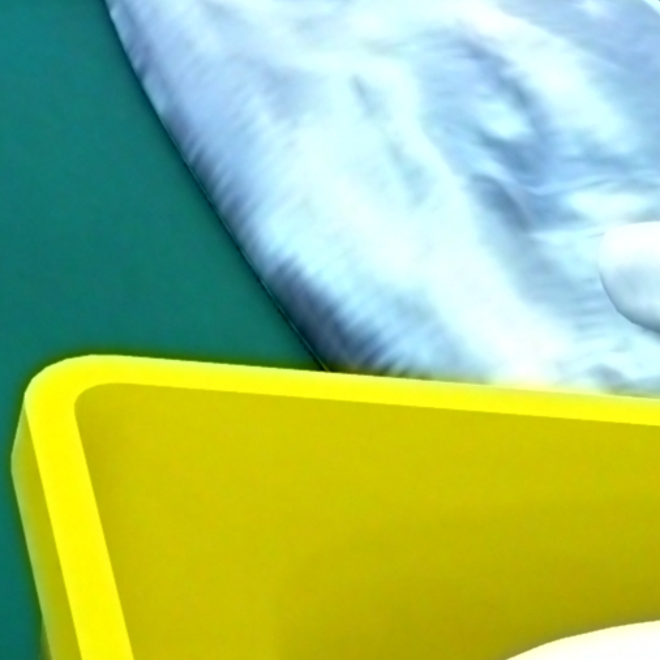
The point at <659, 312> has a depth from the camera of 1043 mm.
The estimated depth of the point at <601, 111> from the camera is 1120 mm.
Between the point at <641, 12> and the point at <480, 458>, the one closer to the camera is the point at <480, 458>.
